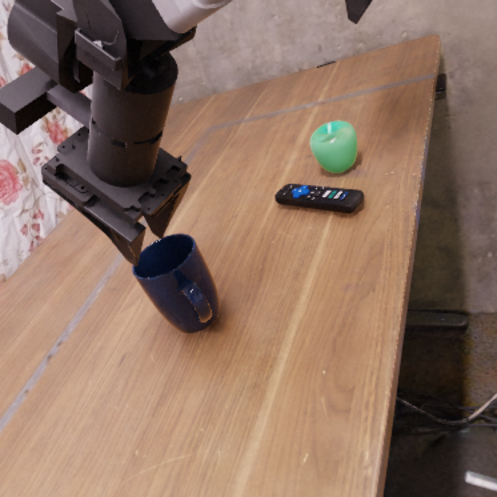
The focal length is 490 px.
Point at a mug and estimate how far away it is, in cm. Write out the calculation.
Position in the image: (175, 292)
Opposite edges: (155, 241), (200, 330)
Apparent size = sqrt((200 - 155)**2 + (330 - 241)**2) = 100 px
True size ~ 12.5 cm
Distance = focal length * true size / apparent size = 490 * 12.5 / 100 = 61.2 cm
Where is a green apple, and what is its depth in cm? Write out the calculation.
Position in the image: (336, 140)
Opposite edges: (333, 121), (333, 172)
Apparent size = 172 - 121 = 51 px
True size ~ 7.7 cm
Distance = focal length * true size / apparent size = 490 * 7.7 / 51 = 74.0 cm
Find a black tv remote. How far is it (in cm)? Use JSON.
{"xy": [287, 196], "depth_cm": 74.2}
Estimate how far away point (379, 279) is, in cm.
56.1
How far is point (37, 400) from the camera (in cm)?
63.7
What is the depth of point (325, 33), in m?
1.145
